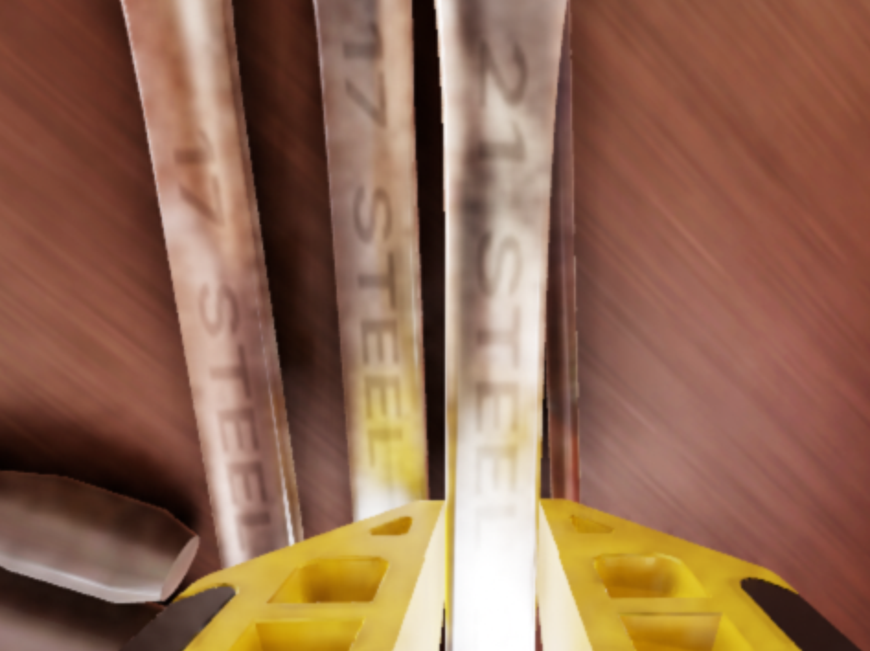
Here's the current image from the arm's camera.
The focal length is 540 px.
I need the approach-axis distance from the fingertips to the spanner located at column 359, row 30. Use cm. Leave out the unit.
2.6
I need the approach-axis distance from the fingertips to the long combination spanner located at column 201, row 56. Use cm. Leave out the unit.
2.2
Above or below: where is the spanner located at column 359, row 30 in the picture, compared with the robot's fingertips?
above
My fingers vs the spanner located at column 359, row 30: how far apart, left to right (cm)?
1.9 to the left
